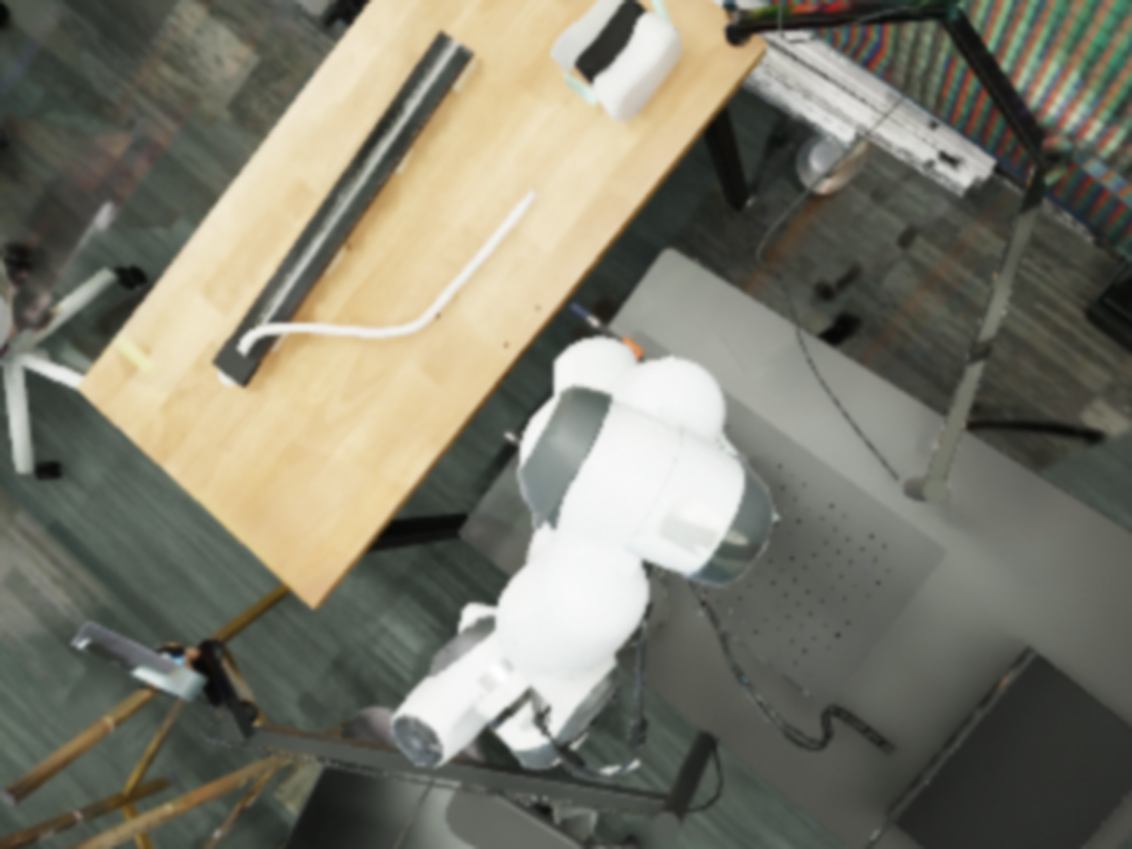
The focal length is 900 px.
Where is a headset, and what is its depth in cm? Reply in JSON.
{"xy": [619, 56], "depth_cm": 136.8}
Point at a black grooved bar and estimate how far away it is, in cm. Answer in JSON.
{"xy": [395, 127], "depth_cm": 147.7}
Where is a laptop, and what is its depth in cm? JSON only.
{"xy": [976, 795], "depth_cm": 135.1}
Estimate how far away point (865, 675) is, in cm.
139.6
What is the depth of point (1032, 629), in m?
1.362
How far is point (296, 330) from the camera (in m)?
1.484
